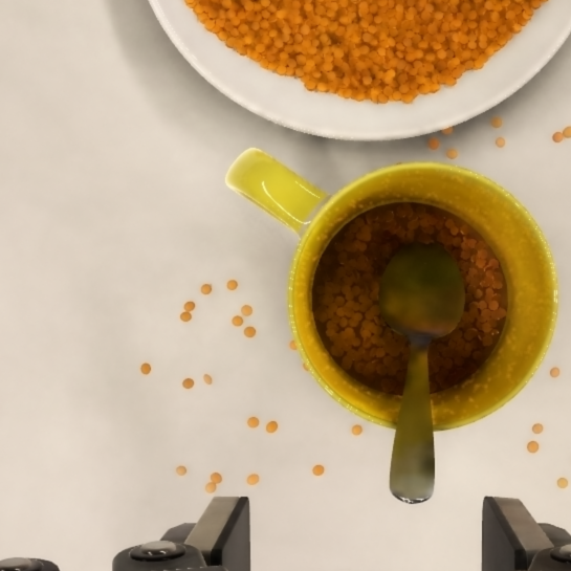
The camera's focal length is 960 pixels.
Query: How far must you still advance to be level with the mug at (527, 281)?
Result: Approx. 14.6 centimetres.
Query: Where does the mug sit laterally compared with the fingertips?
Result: 5.7 centimetres right, roughly.
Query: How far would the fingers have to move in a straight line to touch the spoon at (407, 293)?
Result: roughly 18.7 centimetres
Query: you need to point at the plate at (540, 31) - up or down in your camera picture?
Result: Shift up, then it points at the plate at (540, 31).
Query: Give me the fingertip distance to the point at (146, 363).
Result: I'd put it at 22.4 centimetres.
